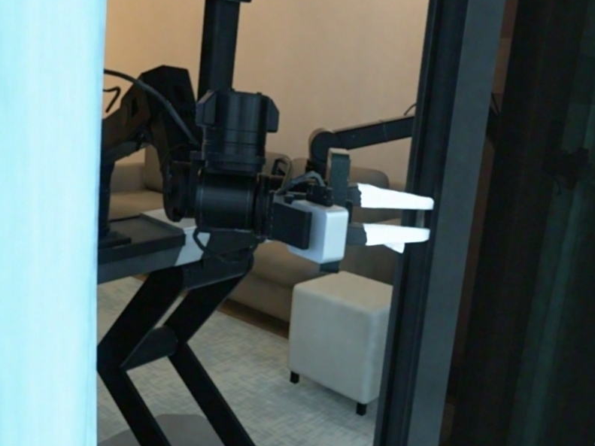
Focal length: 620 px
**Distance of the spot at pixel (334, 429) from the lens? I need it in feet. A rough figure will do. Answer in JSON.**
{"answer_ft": 7}

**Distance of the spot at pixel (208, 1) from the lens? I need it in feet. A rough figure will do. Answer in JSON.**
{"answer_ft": 4}

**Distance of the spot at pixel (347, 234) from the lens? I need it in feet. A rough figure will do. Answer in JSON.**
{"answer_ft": 2}

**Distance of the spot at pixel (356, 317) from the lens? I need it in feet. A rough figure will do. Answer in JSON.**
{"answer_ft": 8}

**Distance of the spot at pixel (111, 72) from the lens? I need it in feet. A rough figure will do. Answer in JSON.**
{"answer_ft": 2}

